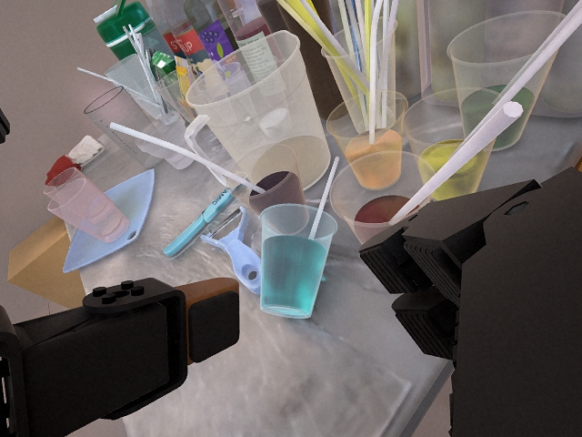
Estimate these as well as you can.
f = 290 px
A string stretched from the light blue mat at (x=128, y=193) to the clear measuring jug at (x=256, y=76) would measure 33.5cm.
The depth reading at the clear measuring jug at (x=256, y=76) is 36.9cm.
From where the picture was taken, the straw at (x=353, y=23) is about 32.6cm away.
